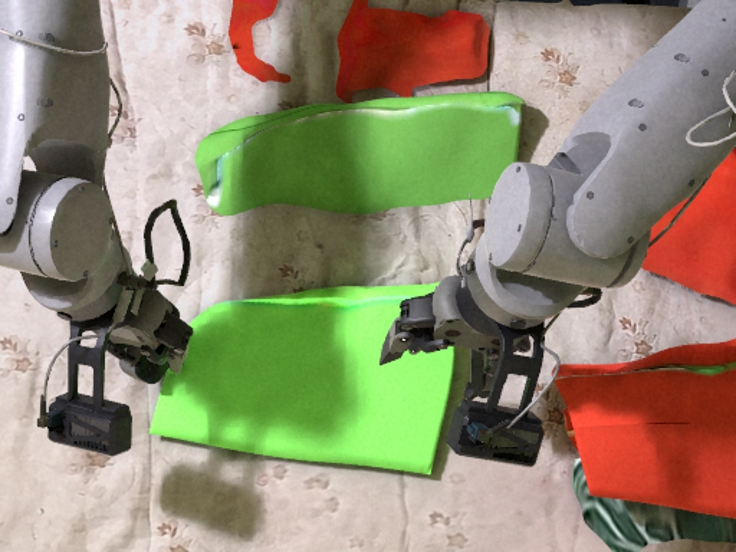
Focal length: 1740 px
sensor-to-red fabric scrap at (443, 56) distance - 5 ft.
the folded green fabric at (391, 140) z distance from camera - 5 ft.
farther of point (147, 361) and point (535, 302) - Point (147, 361).
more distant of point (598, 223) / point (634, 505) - Point (634, 505).
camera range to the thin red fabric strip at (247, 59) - 5 ft.
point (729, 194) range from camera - 5 ft.
